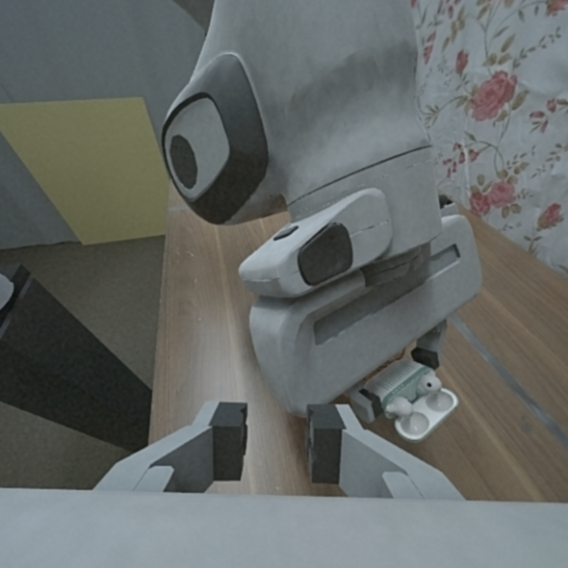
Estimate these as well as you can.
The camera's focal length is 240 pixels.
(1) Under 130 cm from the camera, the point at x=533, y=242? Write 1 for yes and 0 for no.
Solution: 1
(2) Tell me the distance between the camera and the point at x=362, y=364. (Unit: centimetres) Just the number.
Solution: 15
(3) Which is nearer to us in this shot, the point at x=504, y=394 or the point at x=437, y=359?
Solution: point at x=437, y=359
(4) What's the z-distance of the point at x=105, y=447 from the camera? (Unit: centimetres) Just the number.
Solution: 92
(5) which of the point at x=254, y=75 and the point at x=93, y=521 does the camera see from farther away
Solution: point at x=254, y=75
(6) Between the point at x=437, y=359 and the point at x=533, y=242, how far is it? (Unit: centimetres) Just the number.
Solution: 52
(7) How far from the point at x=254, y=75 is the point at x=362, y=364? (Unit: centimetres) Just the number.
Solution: 17
